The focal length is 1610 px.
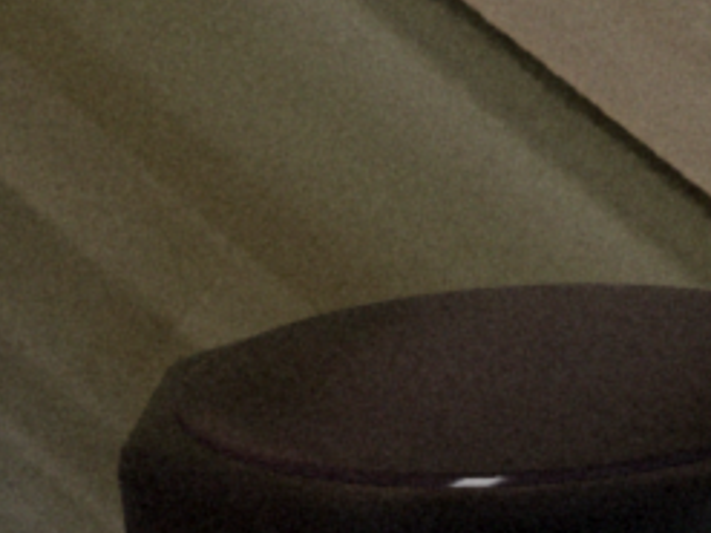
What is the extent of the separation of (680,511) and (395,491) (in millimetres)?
21

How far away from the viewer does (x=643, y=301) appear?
0.543 ft

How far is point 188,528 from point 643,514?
0.04 metres

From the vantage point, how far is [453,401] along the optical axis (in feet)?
0.45

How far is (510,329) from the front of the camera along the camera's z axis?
15.8cm

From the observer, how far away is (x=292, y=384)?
146 mm

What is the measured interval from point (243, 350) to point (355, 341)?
11mm

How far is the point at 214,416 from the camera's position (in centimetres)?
13.9

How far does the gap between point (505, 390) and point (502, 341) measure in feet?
0.05

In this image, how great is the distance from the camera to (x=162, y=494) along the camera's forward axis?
13.1 cm

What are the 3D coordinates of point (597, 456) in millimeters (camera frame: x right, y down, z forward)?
(18, 14, 119)

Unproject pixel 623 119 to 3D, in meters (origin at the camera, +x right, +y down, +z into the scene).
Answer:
(0.050, -0.028, 0.301)

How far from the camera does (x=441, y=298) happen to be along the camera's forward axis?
174 millimetres

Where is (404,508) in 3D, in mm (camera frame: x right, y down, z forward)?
(4, 17, 116)

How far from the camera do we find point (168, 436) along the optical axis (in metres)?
0.14

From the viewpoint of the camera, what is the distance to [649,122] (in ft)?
0.98
